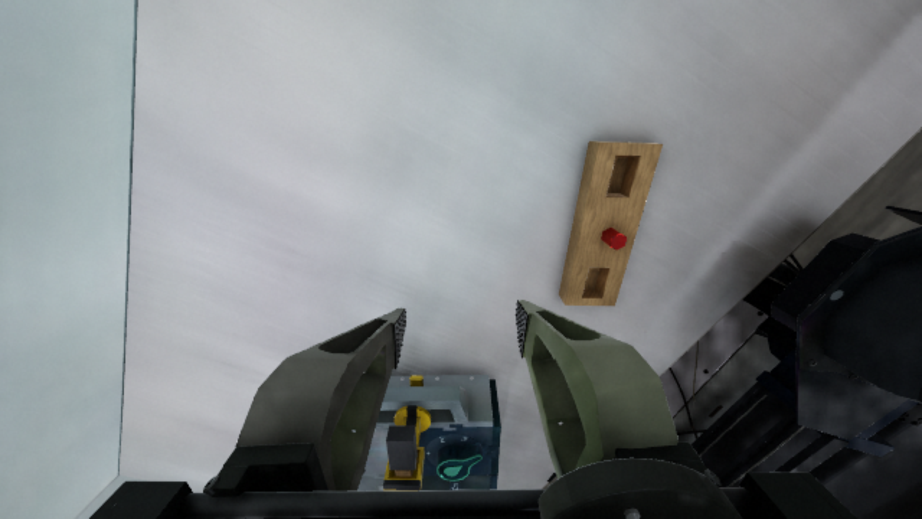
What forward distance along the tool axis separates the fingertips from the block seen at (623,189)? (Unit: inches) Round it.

around 8 inches

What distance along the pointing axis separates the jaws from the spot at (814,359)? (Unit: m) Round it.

around 0.10 meters

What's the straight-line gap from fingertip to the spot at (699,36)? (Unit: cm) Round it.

around 35 centimeters

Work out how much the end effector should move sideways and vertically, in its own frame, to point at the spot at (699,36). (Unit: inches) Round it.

right 9 inches and up 7 inches

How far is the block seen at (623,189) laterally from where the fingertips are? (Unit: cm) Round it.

right 18 centimeters

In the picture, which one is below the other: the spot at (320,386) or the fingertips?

the spot at (320,386)

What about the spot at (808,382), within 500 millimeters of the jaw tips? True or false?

true

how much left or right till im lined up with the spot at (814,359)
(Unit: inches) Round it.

right 14 inches

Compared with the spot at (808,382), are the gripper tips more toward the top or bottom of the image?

top

